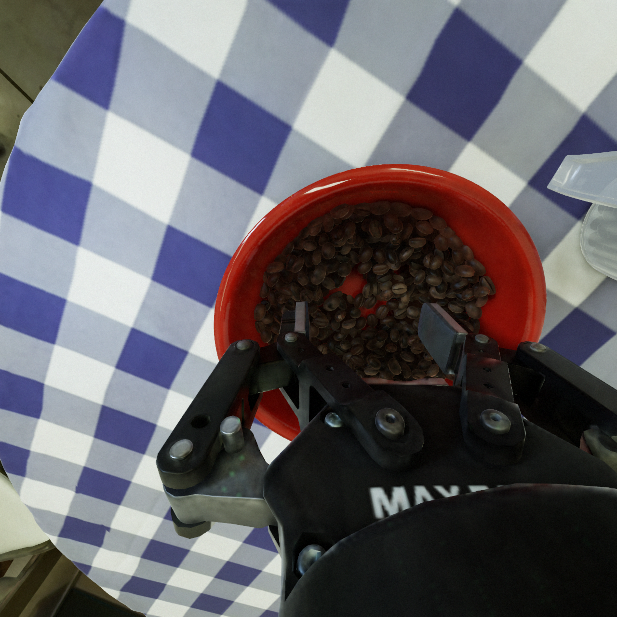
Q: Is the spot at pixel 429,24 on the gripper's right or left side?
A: My answer: right.
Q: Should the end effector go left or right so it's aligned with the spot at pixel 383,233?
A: right
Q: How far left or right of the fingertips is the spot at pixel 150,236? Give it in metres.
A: From here, 0.127 m to the left.
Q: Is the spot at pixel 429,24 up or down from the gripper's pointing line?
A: You'd move up.
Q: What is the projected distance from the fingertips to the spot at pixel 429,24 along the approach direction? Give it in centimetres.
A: Around 3.0 cm forward.
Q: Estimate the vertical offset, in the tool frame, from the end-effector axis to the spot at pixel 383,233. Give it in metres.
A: You'd move 0.043 m up.
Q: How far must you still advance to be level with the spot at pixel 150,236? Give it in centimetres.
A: The spot at pixel 150,236 is 3.0 cm ahead.
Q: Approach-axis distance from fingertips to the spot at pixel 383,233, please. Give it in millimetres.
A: Around 11 mm forward.
